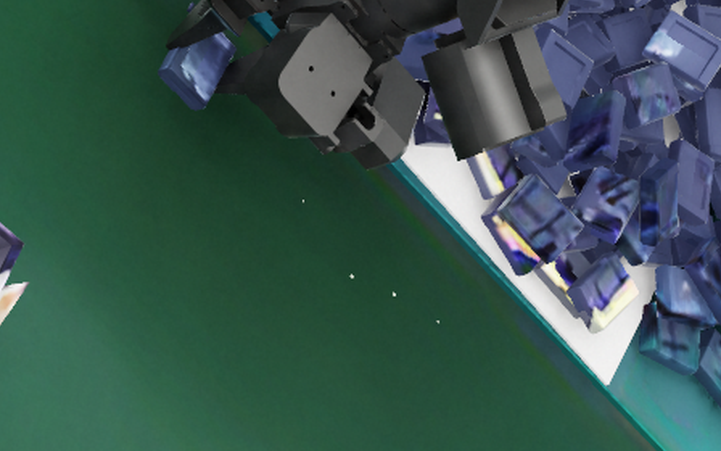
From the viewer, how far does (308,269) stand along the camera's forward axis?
6.911 ft

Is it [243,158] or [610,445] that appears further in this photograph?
[610,445]

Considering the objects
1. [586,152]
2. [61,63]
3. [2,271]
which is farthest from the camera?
[586,152]

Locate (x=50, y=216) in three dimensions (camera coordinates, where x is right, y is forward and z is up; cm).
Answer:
(-17.1, 196.8, 0.5)

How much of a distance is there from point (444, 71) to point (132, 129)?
0.212 metres

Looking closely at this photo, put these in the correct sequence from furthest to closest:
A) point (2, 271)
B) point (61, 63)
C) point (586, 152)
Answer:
point (586, 152) → point (61, 63) → point (2, 271)

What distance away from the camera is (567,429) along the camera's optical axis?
7.367 ft

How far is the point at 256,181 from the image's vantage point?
2091 millimetres

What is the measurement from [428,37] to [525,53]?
0.855 ft

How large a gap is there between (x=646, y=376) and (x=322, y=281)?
289 mm

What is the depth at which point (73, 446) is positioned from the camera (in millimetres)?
1944

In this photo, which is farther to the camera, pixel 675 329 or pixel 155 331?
pixel 675 329

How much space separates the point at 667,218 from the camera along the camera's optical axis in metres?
2.255

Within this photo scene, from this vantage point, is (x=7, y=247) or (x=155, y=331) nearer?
(x=7, y=247)

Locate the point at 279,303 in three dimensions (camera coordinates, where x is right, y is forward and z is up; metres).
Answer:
(-0.047, 2.083, -0.046)

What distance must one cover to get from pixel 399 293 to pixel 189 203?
175 millimetres

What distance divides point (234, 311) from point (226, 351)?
0.085 feet

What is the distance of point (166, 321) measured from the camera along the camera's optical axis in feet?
6.610

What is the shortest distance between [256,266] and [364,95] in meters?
0.170

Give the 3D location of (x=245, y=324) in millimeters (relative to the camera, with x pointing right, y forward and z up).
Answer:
(-66, 2059, -57)

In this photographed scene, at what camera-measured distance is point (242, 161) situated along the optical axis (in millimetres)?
2085

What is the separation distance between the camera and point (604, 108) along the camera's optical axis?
2.195m

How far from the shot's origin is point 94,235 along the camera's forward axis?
1.988m
